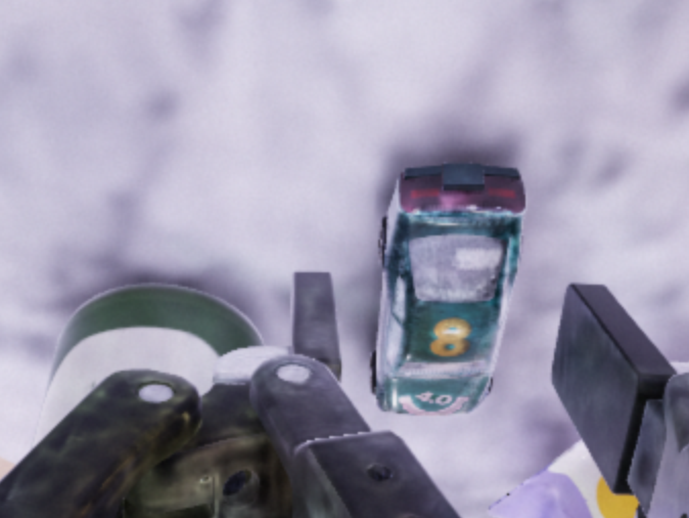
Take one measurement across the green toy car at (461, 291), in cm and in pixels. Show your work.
Physical span ≈ 2.5 cm
Edge pixels: (382, 282), (510, 297)
Span in the image = √((510 − 382)² + (297 − 282)²) = 129 px
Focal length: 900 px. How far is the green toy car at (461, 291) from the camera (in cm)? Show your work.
Distance = focal length × physical span / span in the image = 900 × 2.5 / 129 = 17.4 cm
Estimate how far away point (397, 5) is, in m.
0.148
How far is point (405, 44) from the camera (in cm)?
15.4
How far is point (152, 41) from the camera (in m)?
0.154
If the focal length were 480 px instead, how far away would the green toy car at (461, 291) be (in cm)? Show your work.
Distance = focal length × physical span / span in the image = 480 × 2.5 / 129 = 9.3 cm
